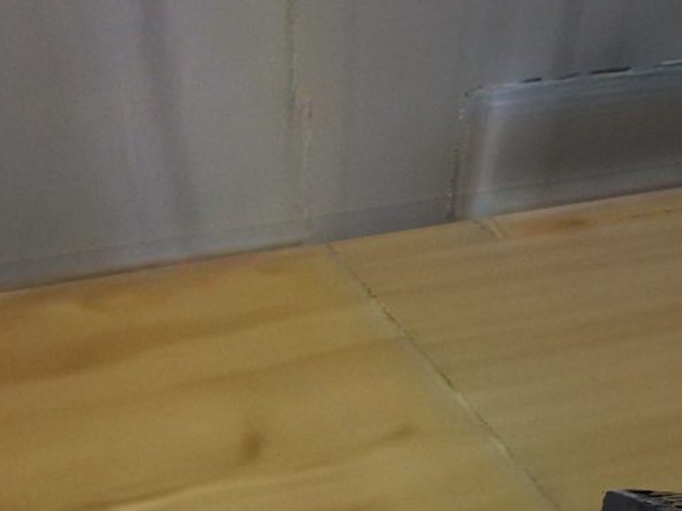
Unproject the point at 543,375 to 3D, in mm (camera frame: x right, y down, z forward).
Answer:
(80, 47, 469)

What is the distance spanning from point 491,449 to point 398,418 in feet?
0.121

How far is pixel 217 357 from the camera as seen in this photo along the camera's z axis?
469mm

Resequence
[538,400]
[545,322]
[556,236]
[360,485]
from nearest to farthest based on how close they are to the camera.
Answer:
[360,485]
[538,400]
[545,322]
[556,236]

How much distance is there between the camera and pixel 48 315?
482 millimetres

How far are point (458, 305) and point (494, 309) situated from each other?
0.015 meters

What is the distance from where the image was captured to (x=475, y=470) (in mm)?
435

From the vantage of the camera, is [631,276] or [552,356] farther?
[631,276]

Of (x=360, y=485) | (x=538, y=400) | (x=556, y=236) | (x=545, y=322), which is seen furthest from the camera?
(x=556, y=236)

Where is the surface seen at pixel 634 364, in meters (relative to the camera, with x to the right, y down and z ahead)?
(0.117, 0.044, 0.476)

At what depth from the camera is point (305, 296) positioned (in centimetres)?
49.6

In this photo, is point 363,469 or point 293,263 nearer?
point 363,469

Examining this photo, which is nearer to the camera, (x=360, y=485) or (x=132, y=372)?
(x=360, y=485)

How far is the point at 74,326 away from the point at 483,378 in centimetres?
16.5

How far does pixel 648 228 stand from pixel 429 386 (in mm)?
141

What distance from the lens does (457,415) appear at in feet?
1.486

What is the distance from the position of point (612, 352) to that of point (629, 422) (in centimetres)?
3.6

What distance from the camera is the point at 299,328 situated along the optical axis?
48.2cm

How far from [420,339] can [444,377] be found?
2.1 cm

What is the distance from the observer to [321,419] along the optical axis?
449mm

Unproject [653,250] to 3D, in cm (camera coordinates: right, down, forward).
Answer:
(13.8, -0.2, 52.5)

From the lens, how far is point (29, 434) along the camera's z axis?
0.438 meters

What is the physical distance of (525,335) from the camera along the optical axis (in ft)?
1.590
